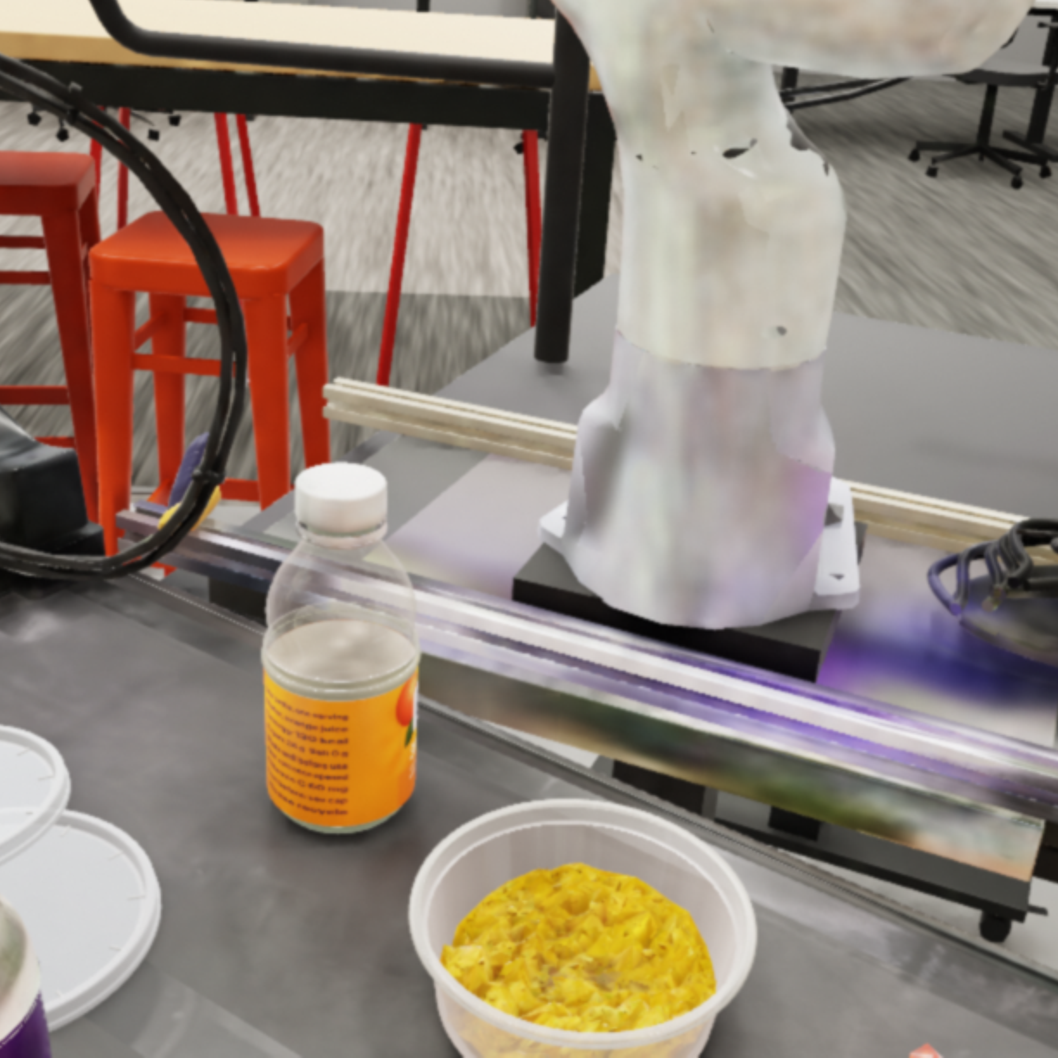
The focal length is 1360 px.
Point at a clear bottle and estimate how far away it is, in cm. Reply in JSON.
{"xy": [358, 592], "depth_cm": 51.2}
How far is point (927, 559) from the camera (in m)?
0.884
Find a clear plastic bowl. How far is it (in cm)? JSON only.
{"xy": [479, 1031], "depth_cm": 43.7}
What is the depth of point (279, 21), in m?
2.086
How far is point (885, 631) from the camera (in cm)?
79.5
